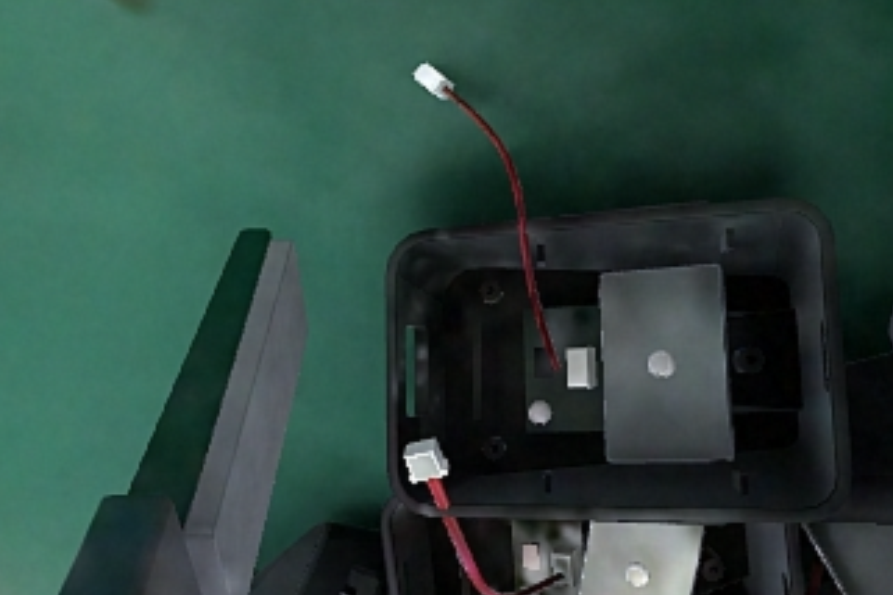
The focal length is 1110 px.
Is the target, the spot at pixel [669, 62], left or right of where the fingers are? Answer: right
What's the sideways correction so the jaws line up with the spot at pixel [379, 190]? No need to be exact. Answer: left by 3 cm
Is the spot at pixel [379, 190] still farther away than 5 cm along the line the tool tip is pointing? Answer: no
